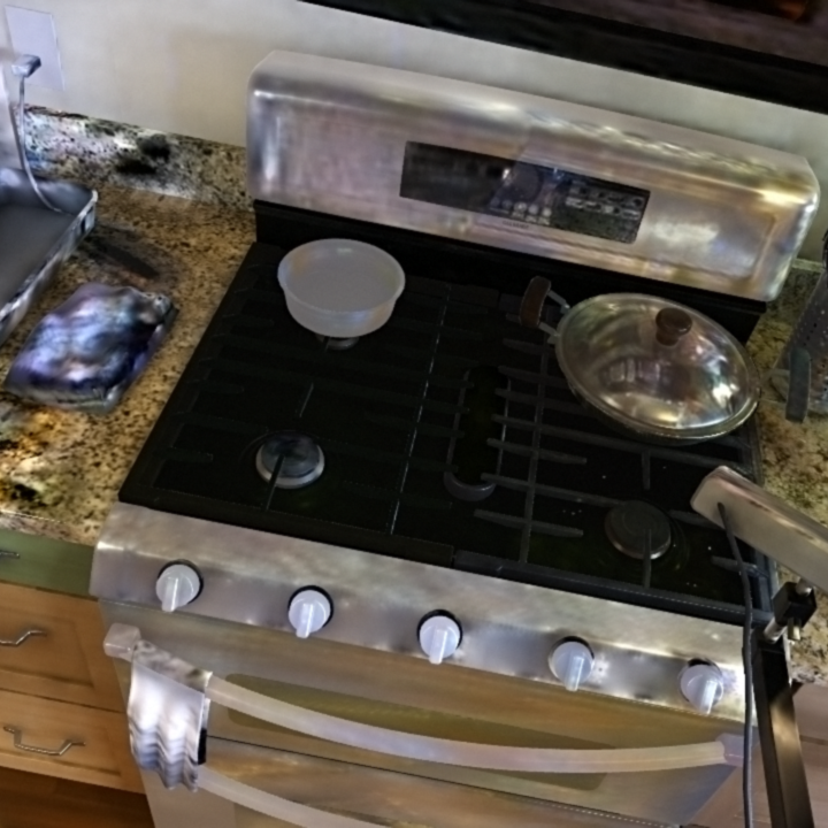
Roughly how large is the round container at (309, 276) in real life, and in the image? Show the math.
True size ≈ 16.0 cm
Edges: (282, 288), (403, 288)
Size in the image = 403 - 282 = 121 px
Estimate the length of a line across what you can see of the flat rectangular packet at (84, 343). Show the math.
True size ≈ 14.2 cm
Edges: (44, 316), (136, 377)
Size in the image = √((136 - 44)² + (377 - 316)²) = 110 px
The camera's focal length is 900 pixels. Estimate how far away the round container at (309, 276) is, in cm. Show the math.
Depth = focal length × true size / size in the image = 900 × 16.0 / 121 = 119.0 cm
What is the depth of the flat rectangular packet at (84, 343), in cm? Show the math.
Depth = focal length × true size / size in the image = 900 × 14.2 / 110 = 116.2 cm
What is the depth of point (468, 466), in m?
1.123
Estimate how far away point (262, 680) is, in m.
1.060
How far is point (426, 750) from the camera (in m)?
0.951
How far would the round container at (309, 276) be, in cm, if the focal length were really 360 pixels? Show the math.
Depth = focal length × true size / size in the image = 360 × 16.0 / 121 = 47.6 cm
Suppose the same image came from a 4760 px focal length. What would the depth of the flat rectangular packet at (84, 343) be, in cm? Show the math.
Depth = focal length × true size / size in the image = 4760 × 14.2 / 110 = 614.5 cm
